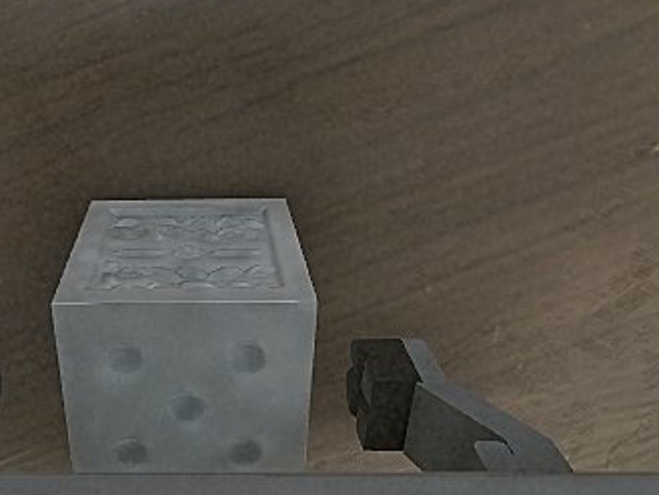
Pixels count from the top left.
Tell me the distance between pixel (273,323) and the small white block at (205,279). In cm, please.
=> 1.8 cm.
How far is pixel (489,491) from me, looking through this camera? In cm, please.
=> 9.7 cm.
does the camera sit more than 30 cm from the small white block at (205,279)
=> No.
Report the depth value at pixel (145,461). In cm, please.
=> 14.1 cm.
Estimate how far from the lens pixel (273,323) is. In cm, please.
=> 13.0 cm.
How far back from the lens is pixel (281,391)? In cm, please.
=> 13.8 cm.
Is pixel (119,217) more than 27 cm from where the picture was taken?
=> No.
